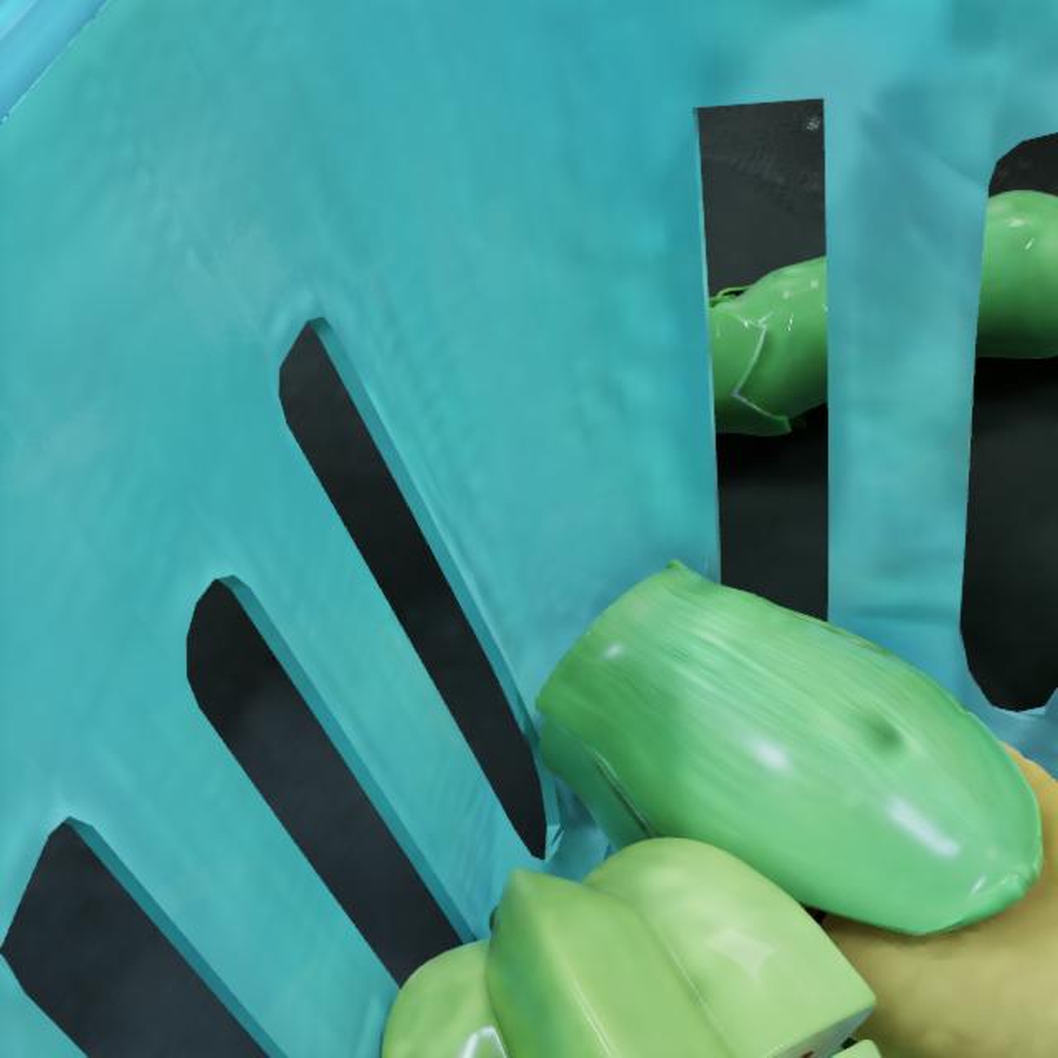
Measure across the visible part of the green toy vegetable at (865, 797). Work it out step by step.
Actual span ≈ 5.8 cm
Endpoints: (555, 667), (1041, 871)
Apparent span = sqrt((1041 - 555)^2 + (871 - 667)^2) = 527 px
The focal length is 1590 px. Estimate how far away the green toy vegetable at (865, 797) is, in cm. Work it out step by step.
Depth = focal length * actual span / apparent span = 1590 * 5.8 / 527 = 17.5 cm
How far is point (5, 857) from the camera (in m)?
0.113
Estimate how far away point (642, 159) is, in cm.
18.0
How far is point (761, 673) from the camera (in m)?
0.175
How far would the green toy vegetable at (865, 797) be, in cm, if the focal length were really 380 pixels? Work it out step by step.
Depth = focal length * actual span / apparent span = 380 * 5.8 / 527 = 4.2 cm
